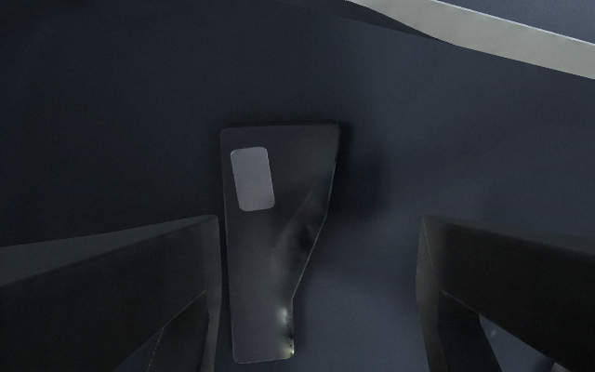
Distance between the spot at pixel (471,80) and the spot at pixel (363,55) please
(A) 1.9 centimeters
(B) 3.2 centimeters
(A)
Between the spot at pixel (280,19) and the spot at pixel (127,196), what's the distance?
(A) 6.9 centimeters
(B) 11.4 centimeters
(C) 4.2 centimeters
(C)
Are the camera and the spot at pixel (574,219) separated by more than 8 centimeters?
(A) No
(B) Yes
(B)
